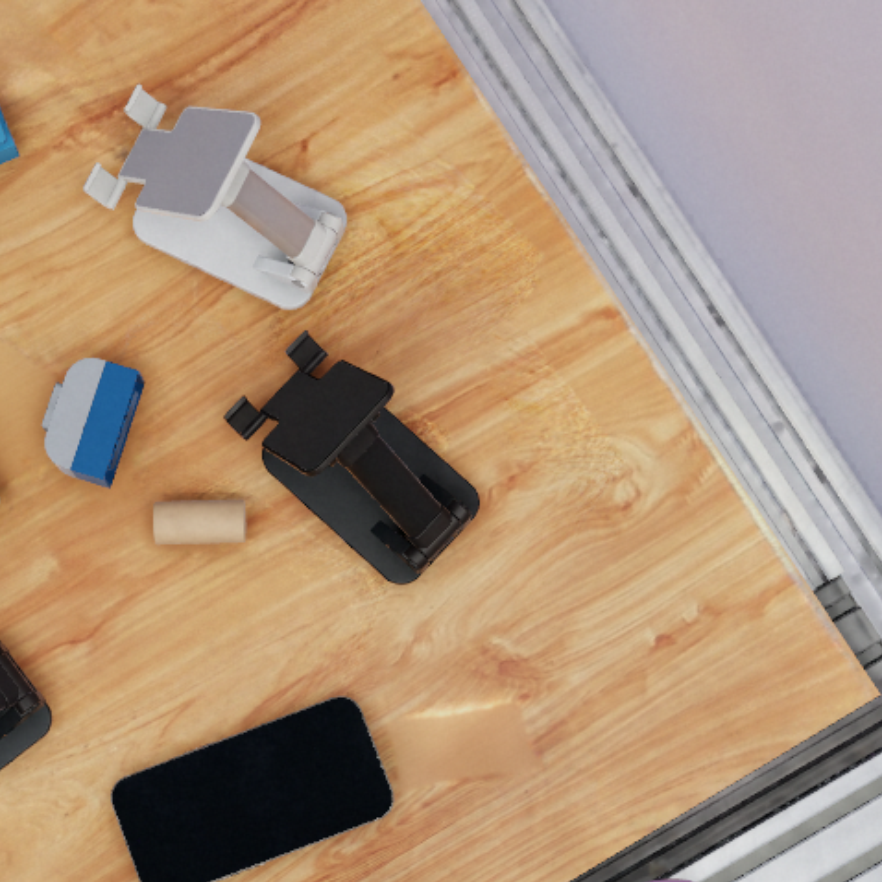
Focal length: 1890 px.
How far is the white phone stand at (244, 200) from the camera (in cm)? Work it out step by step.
Real size ≈ 12.6 cm
Edges: (134, 145), (336, 247)
Apparent size = √((336 − 134)² + (247 − 145)²) = 226 px
Depth = focal length × real size ÷ apparent size = 1890 × 12.6 ÷ 226 = 105.4 cm
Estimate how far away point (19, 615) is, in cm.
106.2
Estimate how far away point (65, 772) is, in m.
1.048
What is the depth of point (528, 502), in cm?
104.7
